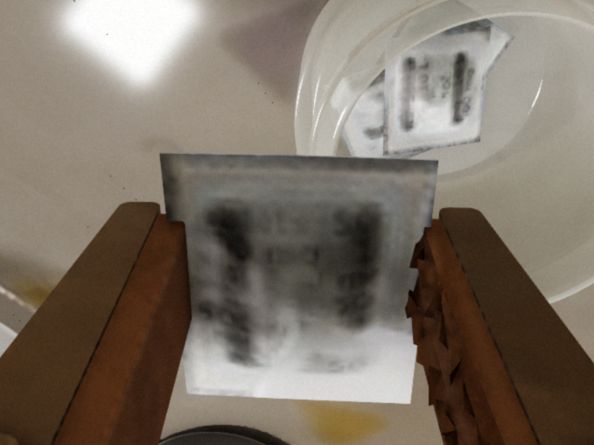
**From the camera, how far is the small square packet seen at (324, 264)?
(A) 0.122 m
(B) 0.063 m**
B

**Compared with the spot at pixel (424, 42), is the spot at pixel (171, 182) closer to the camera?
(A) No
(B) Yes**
B

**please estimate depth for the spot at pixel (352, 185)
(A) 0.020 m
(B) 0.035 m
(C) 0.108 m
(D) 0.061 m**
D

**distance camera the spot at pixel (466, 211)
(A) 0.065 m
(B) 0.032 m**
A

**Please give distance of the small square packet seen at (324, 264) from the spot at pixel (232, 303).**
0.011 m

